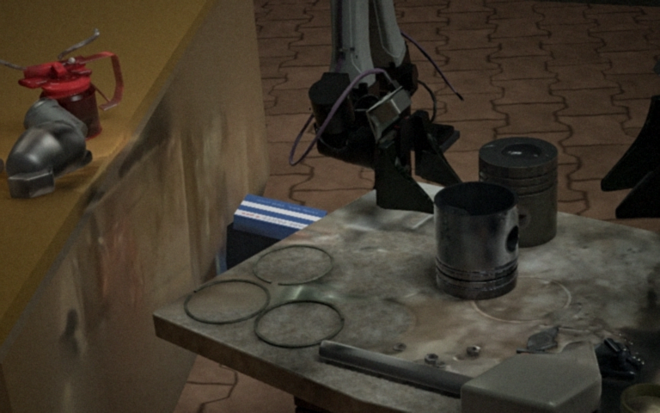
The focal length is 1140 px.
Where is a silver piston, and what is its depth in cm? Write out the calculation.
Location: (462, 270)
Edges: (475, 181), (477, 300)
Apparent size = sqrt((477 - 475)^2 + (300 - 181)^2) = 119 px
Actual size: about 15.6 cm
Depth = focal length * actual size / apparent size = 1140 * 15.6 / 119 = 149.4 cm
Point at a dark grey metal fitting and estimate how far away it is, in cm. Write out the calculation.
Location: (54, 154)
Edges: (7, 174), (79, 119)
Apparent size = sqrt((79 - 7)^2 + (174 - 119)^2) = 91 px
Actual size: about 13.1 cm
Depth = focal length * actual size / apparent size = 1140 * 13.1 / 91 = 164.1 cm
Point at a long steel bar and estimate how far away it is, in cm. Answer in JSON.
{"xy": [375, 358], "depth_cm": 130.1}
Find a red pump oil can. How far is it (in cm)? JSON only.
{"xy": [64, 85], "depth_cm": 167.4}
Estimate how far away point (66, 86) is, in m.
1.674
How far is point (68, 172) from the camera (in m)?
1.596
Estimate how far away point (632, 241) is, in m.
1.552
